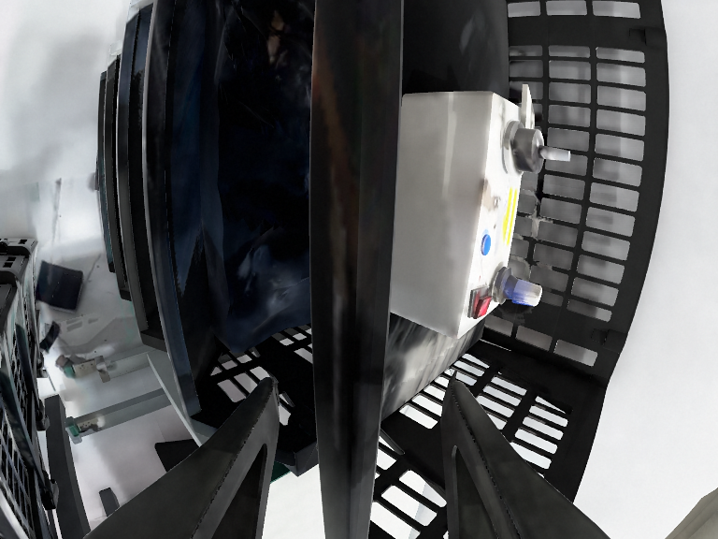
distance camera to point [562, 343] - 37 centimeters
the black crate at [352, 281] camera distance - 7 centimeters
viewer distance to the white box at [443, 197] - 18 centimeters
point [186, 386] distance from viewpoint - 25 centimeters
point [648, 275] depth (from camera) - 28 centimeters
